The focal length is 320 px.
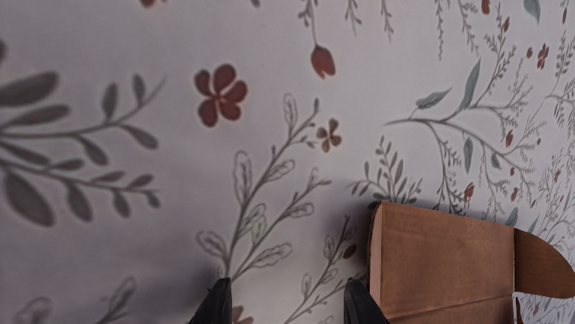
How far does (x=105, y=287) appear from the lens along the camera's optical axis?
0.276 feet

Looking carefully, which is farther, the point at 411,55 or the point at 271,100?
the point at 411,55

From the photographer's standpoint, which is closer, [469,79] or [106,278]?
[106,278]

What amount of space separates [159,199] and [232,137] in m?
0.027

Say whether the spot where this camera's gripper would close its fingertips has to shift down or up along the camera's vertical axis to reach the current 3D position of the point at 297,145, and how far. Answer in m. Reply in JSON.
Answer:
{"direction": "up", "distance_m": 0.046}

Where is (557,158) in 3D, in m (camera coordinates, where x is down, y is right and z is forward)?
(-0.003, 0.245, 0.289)

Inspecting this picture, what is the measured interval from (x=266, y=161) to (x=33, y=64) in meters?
0.063

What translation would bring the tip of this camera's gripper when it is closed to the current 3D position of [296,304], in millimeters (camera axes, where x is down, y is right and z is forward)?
(18, 3, 31)

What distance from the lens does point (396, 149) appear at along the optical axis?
145 millimetres

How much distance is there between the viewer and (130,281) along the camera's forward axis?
8.8cm

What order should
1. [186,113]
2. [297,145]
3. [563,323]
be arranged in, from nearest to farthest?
1. [186,113]
2. [297,145]
3. [563,323]

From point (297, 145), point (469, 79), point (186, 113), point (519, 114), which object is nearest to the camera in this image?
point (186, 113)

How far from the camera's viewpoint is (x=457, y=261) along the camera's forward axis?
181 mm

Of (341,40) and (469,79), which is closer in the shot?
(341,40)

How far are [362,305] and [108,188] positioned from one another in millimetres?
71

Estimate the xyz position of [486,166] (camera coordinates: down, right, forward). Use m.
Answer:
(0.003, 0.128, 0.204)

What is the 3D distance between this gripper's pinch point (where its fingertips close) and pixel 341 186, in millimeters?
48

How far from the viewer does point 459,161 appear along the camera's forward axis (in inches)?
7.16

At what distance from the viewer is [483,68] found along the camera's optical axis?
0.569ft

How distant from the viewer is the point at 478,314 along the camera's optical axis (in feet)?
0.640

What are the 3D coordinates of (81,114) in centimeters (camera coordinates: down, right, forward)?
(-1.1, -4.7, 7.2)

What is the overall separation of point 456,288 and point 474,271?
2.6cm

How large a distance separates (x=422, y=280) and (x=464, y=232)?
0.053 metres

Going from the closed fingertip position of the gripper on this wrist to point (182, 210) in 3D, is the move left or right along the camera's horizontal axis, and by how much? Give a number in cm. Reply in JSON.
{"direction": "left", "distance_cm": 3.1}

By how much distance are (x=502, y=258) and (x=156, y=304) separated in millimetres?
234

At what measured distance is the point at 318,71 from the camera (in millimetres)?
109

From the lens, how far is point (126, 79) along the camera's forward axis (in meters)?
0.076
